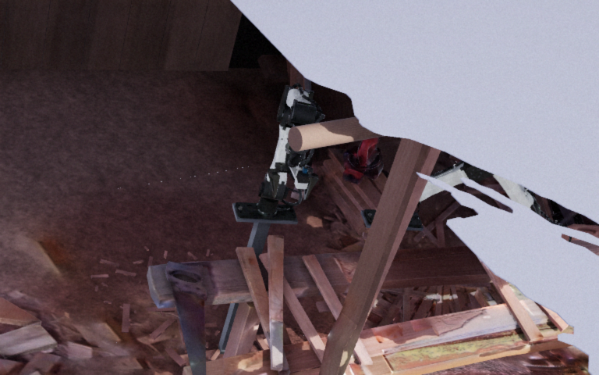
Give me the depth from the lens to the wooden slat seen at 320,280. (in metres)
3.62 m
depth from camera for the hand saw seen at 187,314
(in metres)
3.37 m
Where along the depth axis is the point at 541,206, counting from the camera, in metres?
5.19 m
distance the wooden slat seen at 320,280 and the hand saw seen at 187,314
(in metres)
0.48 m
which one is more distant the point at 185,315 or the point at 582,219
the point at 582,219
